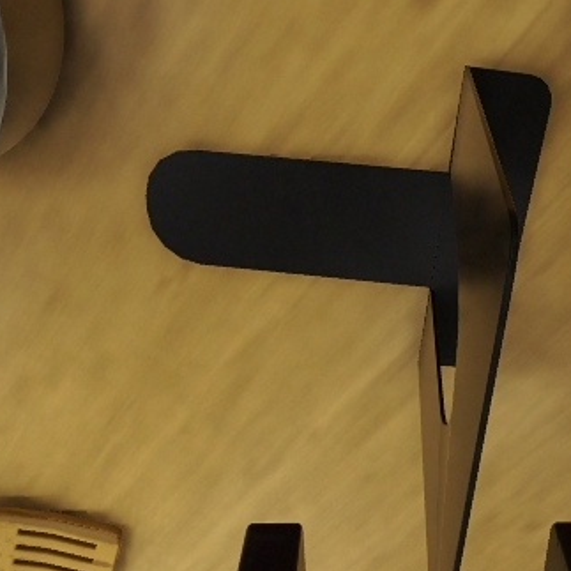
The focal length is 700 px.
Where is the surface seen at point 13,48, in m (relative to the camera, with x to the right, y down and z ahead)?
(-0.077, -0.067, 0.223)

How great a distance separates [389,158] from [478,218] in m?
0.117

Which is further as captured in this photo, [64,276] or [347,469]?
[347,469]

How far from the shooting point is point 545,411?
303mm

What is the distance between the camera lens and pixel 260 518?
34.9 centimetres

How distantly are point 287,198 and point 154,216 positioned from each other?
0.052m

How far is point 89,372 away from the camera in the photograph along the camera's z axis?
1.057 ft

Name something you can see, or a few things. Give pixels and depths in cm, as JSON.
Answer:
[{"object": "black metal bookend", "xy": [218, 197], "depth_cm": 27.8}, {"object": "wooden slotted spatula", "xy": [23, 548], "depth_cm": 36.2}]

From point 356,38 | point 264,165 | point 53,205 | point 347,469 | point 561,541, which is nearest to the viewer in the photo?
point 561,541

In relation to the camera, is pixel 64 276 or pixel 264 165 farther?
pixel 64 276

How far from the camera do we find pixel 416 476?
0.327 metres

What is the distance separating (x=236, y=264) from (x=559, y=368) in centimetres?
14.6

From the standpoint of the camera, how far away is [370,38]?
250 mm

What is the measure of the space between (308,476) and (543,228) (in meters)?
0.160

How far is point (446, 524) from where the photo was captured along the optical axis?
6.37 inches

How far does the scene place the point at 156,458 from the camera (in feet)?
1.113

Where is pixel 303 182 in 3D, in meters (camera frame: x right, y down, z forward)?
(0.008, -0.038, 0.272)

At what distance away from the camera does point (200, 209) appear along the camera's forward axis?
0.281 meters
